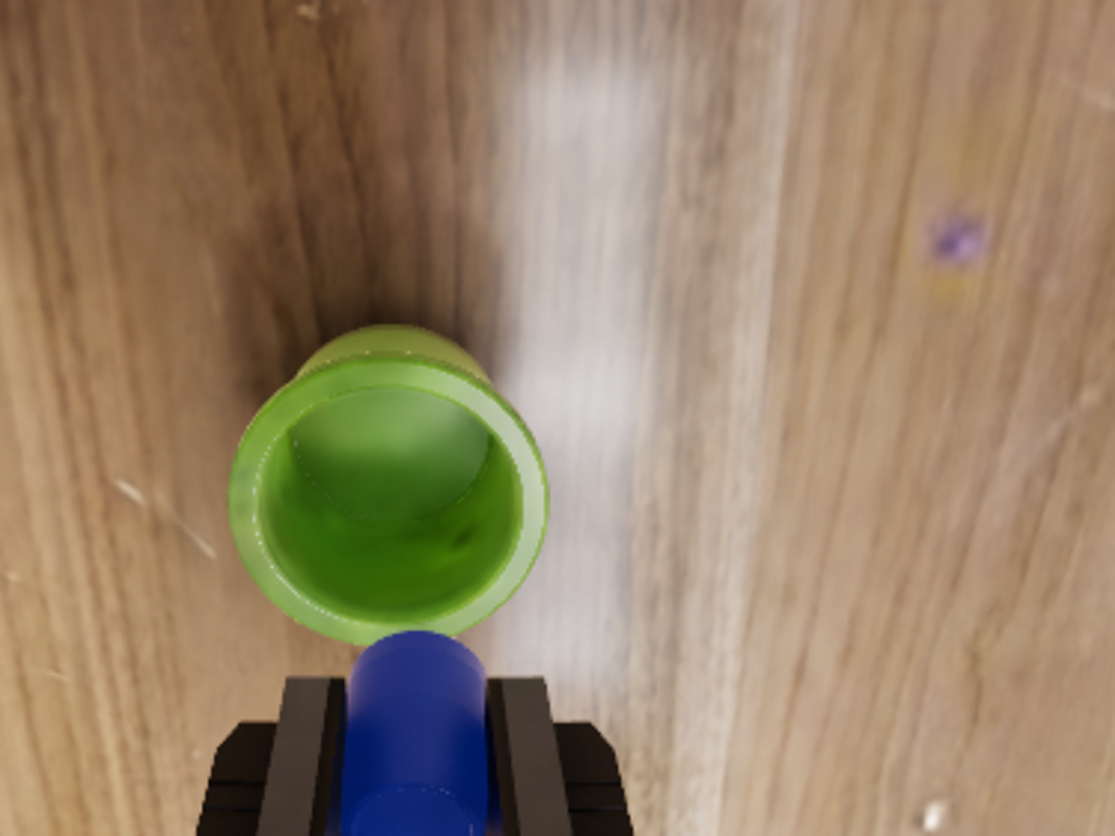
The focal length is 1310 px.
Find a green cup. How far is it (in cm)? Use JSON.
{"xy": [355, 542], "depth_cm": 23.8}
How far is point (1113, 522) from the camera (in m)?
0.250
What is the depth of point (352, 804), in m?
0.142
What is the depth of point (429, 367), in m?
0.200
